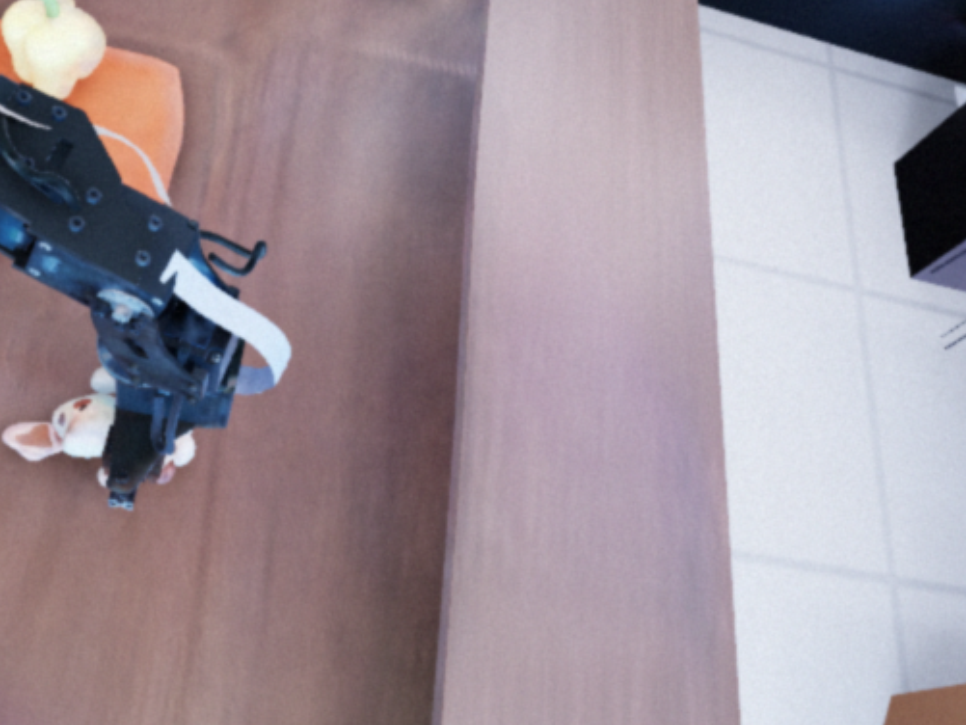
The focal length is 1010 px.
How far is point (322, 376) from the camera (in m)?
0.591
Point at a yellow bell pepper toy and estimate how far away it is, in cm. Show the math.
Pixel: (35, 39)
Edges: (12, 3), (85, 76)
Apparent span = sqrt((85 - 12)**2 + (76 - 3)**2) = 103 px
True span ~ 5.6 cm
Distance = focal length * true span / apparent span = 1010 * 5.6 / 103 = 54.9 cm
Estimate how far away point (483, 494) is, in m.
0.451
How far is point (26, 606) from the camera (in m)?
0.494
